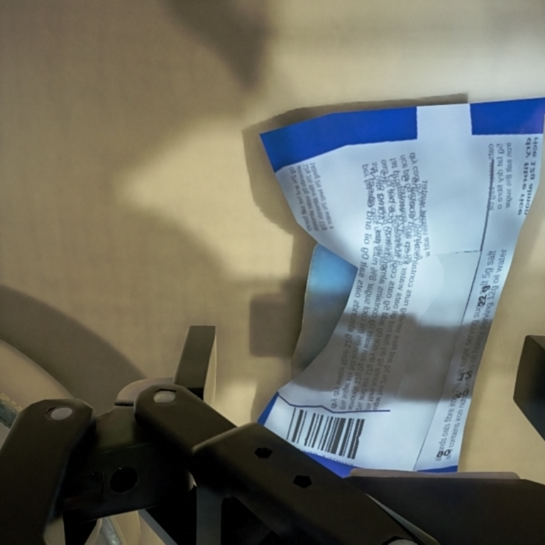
Operator: does the point at (427, 204) exceed 31 cm in distance from the camera
(A) No
(B) Yes
Robot: A
Operator: Less than 10 cm between the lens and the point at (279, 391)?
(A) No
(B) Yes
Robot: A
Operator: From this vantage point, how far off is the point at (217, 81)?
(A) 32.7 cm
(B) 15.6 cm
(C) 68.5 cm
(D) 143.5 cm
Robot: B
Operator: Say whether the point at (364, 191) is located less than 6 cm from the camera that shot this.
(A) Yes
(B) No
Robot: B
Operator: What's the depth to the point at (438, 443)?
(A) 17.8 cm
(B) 9.9 cm
(C) 32.0 cm
Robot: A
